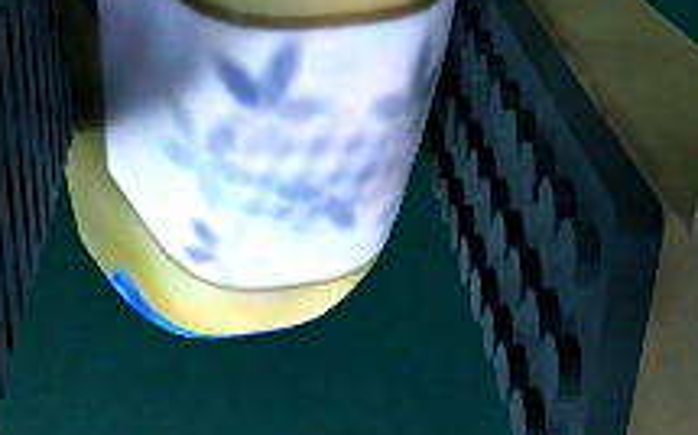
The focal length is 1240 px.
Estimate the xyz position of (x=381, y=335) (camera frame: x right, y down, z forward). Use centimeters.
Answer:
(0.8, 3.0, 31.3)

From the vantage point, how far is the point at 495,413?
0.36 meters

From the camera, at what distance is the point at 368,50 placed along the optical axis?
7.4 centimetres

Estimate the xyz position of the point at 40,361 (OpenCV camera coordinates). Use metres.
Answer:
(-0.079, 0.037, 0.313)

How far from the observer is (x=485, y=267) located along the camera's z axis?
0.07 m

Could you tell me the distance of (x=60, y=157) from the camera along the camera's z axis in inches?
3.68

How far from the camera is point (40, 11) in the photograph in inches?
3.30

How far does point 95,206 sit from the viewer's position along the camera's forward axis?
4.14 inches

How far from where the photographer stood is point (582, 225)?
54 millimetres

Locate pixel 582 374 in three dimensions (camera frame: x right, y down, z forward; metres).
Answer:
(0.010, 0.007, 0.056)

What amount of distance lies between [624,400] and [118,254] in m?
0.06

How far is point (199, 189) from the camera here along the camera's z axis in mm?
82

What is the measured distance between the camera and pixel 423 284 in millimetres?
292
